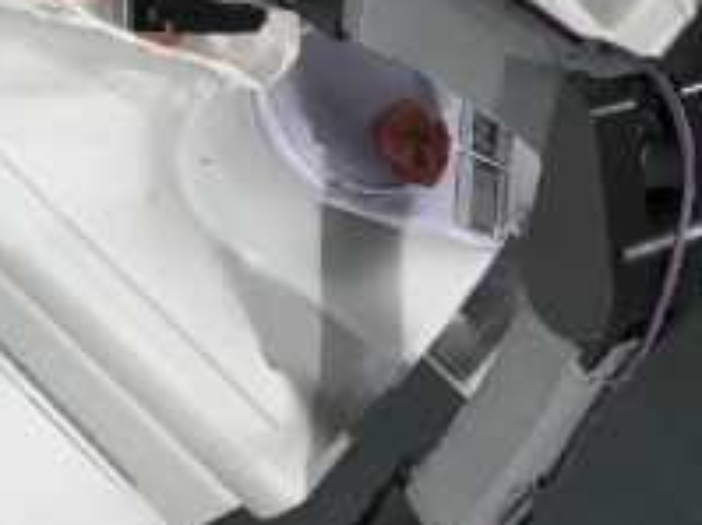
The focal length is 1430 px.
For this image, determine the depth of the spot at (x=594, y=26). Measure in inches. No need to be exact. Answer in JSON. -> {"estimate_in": 43}
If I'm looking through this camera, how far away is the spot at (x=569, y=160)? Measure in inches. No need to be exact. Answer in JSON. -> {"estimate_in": 26}
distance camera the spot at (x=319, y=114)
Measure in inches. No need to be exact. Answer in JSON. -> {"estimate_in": 42}
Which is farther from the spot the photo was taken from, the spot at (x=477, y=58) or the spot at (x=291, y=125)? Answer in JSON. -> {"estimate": "spot at (x=291, y=125)"}
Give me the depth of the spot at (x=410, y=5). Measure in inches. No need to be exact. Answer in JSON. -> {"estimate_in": 30}
